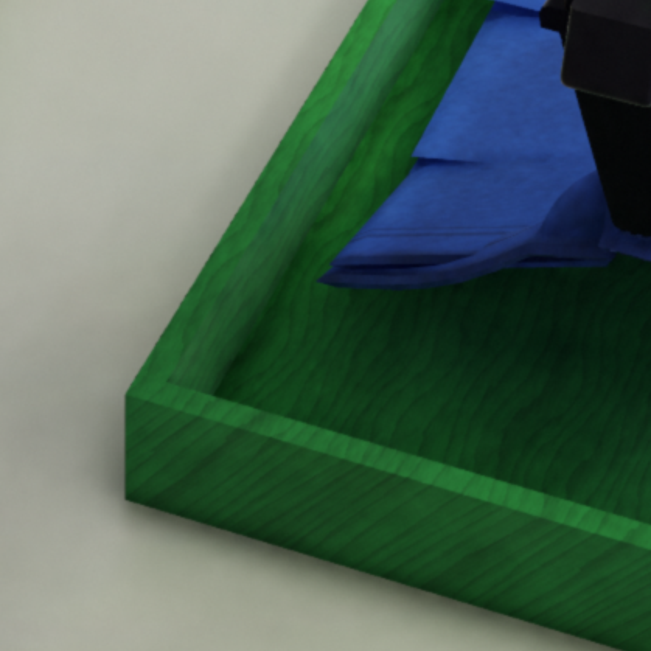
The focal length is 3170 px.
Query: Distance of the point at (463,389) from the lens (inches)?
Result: 34.0 in
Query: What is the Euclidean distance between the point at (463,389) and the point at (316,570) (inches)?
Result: 3.0 in
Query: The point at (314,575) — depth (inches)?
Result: 32.2 in
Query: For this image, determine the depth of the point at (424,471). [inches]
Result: 31.2 in
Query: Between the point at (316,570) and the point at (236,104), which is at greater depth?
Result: the point at (236,104)
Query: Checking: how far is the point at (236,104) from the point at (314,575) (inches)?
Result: 7.5 in
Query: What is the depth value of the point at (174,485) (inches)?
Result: 32.4 in
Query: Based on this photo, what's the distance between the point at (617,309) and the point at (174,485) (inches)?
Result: 5.7 in
